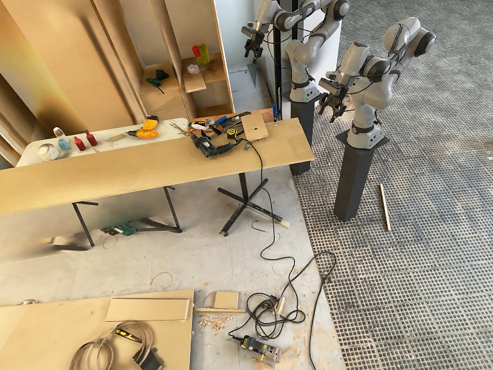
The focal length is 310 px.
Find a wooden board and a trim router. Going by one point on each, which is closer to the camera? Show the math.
Wooden board: pixel (248, 121), depth ~ 212.6 cm
Trim router: pixel (246, 345), depth ~ 192.2 cm
Comparison: 192.2 < 212.6
Answer: trim router
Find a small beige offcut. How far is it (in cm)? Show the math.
Pixel: (228, 300)
Opposite edges: (215, 299), (238, 300)
Apparent size = sqrt((238 - 215)**2 + (300 - 299)**2) = 23 px
Physical size ~ 16.0 cm
Depth = focal length * physical size / apparent size = 310 * 16.0 / 23 = 215.7 cm
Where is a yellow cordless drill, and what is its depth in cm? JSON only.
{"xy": [155, 120], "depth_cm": 228.5}
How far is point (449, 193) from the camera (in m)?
2.635
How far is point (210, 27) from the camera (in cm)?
285.7
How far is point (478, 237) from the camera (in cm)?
235.9
